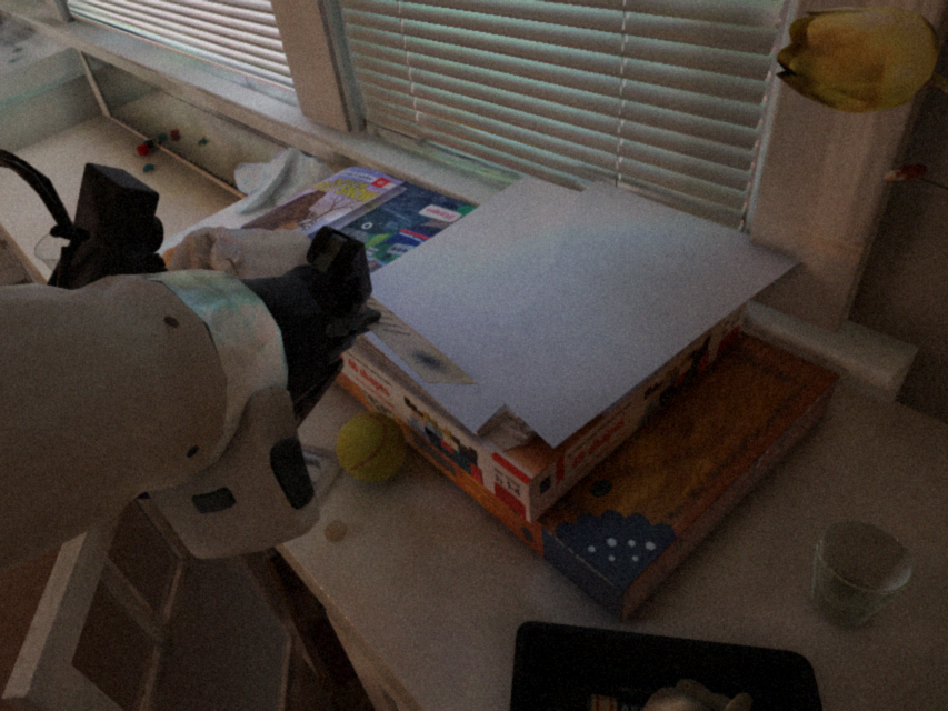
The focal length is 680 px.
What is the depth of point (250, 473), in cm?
28.0
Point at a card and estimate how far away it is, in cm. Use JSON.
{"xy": [403, 341], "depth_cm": 46.0}
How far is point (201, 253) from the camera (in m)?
0.71
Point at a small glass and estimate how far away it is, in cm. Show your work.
Location: (868, 574)
Edges: (815, 607), (890, 533)
Size in pixels = √((890 − 815)² + (607 − 533)²) = 105 px
Actual size ≈ 7.0 cm
Depth = focal length × actual size ÷ size in pixels = 680 × 7.0 ÷ 105 = 45.3 cm
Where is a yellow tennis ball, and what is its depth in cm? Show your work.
Location: (385, 442)
Edges: (366, 481), (375, 412)
Size in pixels = √((375 − 366)² + (481 − 412)²) = 70 px
Actual size ≈ 6.1 cm
Depth = focal length × actual size ÷ size in pixels = 680 × 6.1 ÷ 70 = 59.3 cm
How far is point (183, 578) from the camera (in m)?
1.01
